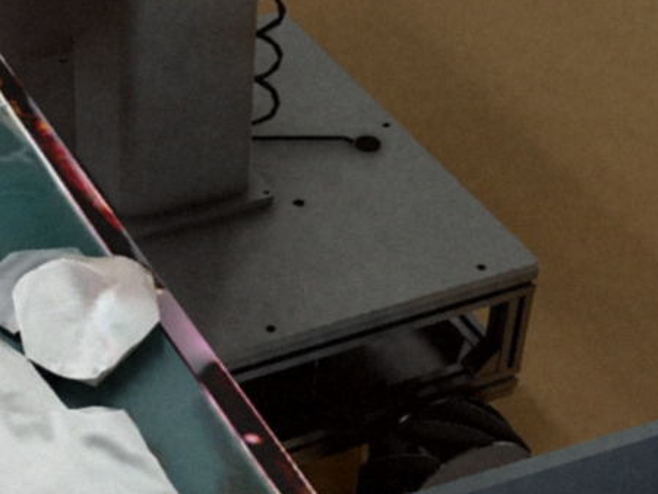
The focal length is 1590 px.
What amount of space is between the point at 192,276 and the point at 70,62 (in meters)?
0.419

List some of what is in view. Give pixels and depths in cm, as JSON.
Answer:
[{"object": "small white rag", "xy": [111, 304], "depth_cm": 80.0}]

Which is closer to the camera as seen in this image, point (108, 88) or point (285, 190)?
point (108, 88)

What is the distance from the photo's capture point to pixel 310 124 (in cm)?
173.7

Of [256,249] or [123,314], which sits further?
[256,249]

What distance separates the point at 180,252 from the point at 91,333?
0.758m

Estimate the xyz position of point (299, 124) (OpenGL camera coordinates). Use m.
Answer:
(-0.033, 0.133, -1.736)

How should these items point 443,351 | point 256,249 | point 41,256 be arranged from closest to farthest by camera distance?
point 41,256 < point 256,249 < point 443,351

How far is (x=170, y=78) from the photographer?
4.851 ft

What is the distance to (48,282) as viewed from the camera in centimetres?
80.1

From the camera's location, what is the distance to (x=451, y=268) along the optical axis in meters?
1.546

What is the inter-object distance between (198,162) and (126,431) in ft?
2.723

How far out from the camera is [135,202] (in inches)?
60.76

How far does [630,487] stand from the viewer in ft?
4.852

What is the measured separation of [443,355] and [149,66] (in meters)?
0.465

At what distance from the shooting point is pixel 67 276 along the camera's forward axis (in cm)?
80.3

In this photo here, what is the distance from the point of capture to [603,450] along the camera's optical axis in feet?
4.699

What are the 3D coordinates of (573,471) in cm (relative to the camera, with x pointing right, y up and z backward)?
(22.0, -20.1, -142.8)
